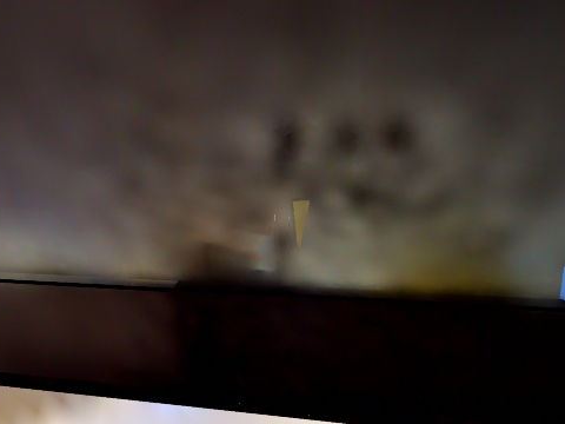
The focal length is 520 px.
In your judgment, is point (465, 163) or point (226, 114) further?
point (226, 114)

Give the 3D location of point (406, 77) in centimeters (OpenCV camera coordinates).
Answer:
(45.9, -49.8, 189.9)

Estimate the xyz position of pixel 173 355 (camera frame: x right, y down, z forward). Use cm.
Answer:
(-57.5, 75.6, 276.4)

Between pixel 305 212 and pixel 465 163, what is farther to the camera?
pixel 305 212

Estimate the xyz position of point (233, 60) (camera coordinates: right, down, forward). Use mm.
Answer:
(-191, -593, 2041)

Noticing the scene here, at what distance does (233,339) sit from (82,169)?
109.5cm

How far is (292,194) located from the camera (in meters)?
2.21

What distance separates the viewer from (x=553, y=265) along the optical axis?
2.04 meters

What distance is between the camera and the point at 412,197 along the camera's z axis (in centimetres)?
208.0

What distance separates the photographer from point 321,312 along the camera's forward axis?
95.21 inches

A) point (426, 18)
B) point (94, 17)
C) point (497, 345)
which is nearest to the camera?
point (426, 18)

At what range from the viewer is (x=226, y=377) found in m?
2.73

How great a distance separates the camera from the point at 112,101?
7.377ft

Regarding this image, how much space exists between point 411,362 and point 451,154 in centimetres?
102.1

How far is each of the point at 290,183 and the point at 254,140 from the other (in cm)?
23.0

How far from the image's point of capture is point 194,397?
279.9 centimetres

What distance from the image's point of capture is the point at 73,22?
2.15 m

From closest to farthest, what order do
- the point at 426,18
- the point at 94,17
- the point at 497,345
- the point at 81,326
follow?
the point at 426,18 → the point at 94,17 → the point at 497,345 → the point at 81,326

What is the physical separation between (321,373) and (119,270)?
1.13 meters

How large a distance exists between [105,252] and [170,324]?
488 mm

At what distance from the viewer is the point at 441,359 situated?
2358 mm

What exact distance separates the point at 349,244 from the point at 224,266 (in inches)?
24.12
